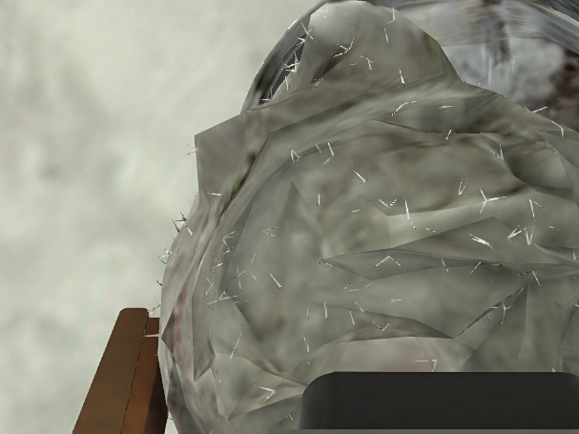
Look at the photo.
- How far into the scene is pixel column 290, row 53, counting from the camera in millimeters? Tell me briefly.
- About 216 millimetres from the camera.
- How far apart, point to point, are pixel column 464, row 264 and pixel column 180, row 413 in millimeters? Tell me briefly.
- Around 44 millimetres, point to point.
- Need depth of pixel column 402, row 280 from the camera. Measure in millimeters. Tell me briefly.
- Estimated at 130 millimetres.
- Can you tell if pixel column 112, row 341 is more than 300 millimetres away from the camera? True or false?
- false
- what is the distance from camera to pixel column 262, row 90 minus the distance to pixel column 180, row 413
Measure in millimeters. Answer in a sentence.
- Pixel column 262, row 90 sits 79 millimetres further back.
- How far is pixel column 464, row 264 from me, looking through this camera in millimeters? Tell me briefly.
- Roughly 124 millimetres.
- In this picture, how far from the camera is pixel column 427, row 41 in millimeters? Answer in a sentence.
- I'd say 140 millimetres.
